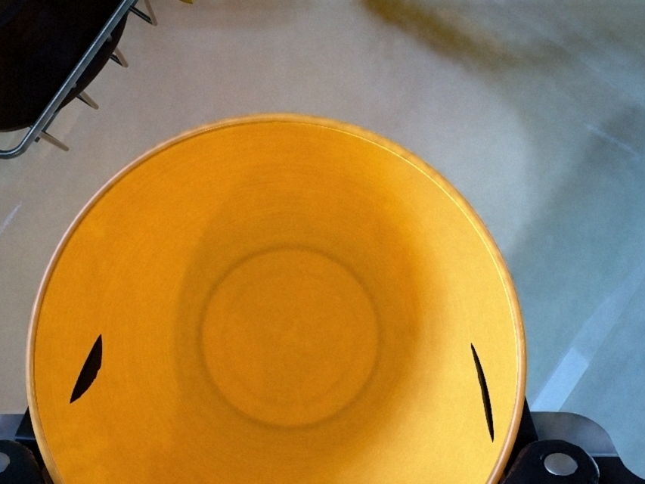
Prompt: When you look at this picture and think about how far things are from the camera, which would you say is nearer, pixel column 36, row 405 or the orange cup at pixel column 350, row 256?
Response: pixel column 36, row 405

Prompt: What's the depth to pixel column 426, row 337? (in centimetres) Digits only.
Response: 19.0

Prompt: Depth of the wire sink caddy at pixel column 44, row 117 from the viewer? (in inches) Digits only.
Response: 12.9

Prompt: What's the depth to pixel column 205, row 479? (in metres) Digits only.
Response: 0.177

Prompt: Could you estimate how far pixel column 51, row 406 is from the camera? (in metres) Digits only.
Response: 0.136

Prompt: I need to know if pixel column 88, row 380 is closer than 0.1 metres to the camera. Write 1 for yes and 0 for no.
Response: 0

